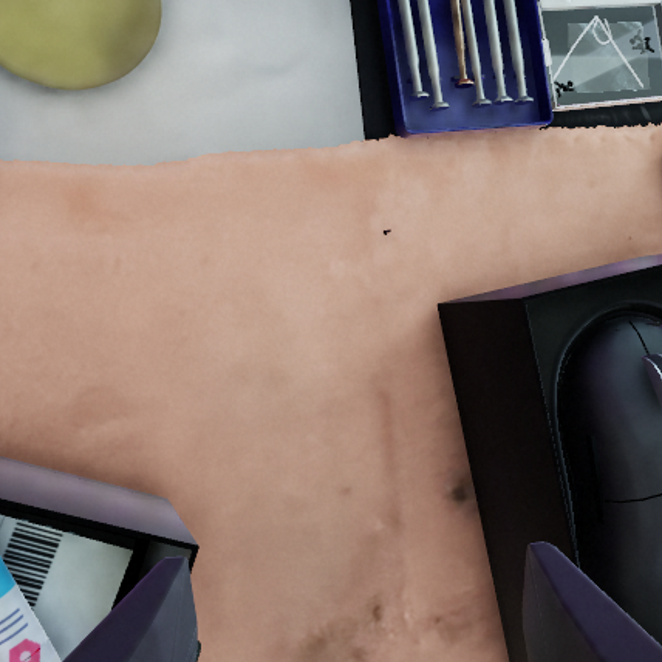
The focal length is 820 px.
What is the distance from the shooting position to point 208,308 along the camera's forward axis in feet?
1.02

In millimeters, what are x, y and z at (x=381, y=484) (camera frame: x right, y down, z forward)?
(20, 62, 333)

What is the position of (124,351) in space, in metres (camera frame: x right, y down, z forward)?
(-0.075, 0.007, 0.301)

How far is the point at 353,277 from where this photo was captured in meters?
0.33

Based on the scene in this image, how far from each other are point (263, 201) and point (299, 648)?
6.78 inches

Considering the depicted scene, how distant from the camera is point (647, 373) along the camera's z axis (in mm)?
301

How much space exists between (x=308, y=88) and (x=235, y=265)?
7.8 centimetres

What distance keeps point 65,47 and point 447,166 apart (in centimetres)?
15.6

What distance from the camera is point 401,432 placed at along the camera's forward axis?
0.34m

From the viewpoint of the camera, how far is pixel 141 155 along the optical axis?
0.30 m

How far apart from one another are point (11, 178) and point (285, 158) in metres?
0.10

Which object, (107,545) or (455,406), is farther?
(455,406)

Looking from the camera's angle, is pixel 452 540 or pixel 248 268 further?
pixel 452 540

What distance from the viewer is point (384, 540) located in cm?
33.3

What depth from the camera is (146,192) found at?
0.30 metres

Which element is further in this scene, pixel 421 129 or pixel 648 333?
pixel 421 129

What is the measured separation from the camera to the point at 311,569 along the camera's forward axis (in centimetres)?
32.4
